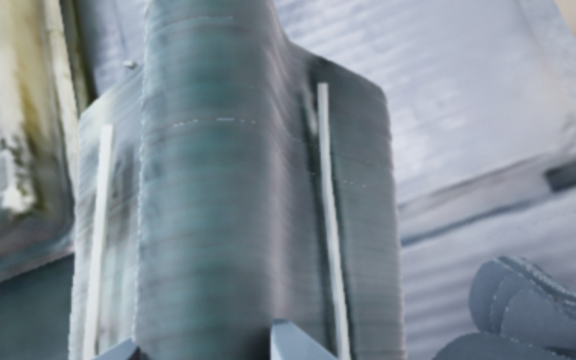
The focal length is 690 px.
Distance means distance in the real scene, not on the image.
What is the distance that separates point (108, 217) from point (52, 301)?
21.7 cm

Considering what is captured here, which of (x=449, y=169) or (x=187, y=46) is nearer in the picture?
(x=187, y=46)

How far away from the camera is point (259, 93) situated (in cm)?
11.2

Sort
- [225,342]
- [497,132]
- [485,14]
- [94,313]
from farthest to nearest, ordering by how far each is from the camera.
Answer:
1. [485,14]
2. [497,132]
3. [94,313]
4. [225,342]

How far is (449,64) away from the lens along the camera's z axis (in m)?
0.30

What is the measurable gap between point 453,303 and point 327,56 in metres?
0.12

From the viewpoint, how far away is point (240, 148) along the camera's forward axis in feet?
0.35

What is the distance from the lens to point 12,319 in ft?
1.10

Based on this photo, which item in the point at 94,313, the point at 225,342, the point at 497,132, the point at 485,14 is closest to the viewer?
the point at 225,342

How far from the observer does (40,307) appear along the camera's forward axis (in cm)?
33.3

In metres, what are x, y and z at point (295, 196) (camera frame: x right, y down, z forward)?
(0.001, 0.003, 0.130)

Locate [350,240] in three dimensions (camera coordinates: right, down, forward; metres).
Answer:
(0.012, 0.012, 0.139)

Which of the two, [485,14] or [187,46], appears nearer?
[187,46]

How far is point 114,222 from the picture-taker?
0.14 m

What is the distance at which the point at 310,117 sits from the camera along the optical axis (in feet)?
0.45

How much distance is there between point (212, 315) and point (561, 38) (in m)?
0.24

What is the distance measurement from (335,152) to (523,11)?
0.20 metres

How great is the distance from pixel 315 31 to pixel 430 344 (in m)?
0.15

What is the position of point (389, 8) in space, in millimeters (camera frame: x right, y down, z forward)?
(47, -80, 321)

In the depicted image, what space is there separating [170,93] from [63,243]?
0.22 m

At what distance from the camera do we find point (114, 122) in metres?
0.14

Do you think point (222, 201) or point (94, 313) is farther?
point (94, 313)

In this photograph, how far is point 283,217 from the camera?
0.12 metres
